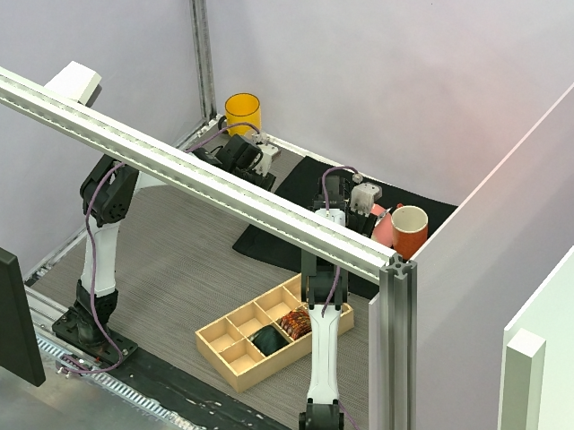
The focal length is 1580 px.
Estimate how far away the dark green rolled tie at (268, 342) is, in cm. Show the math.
Physical size ≈ 5.8 cm
Edges: (260, 351), (278, 332)
Apparent size = √((278 - 260)² + (351 - 332)²) = 26 px
Depth = focal length · physical size / apparent size = 1580 · 5.8 / 26 = 352.5 cm
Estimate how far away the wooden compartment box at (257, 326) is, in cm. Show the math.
Physical size ≈ 17.3 cm
Edges: (244, 303), (281, 369)
Apparent size = √((281 - 244)² + (369 - 303)²) = 76 px
Depth = focal length · physical size / apparent size = 1580 · 17.3 / 76 = 359.7 cm
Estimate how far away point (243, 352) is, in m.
3.415
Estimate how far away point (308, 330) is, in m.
3.388
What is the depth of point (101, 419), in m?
3.316
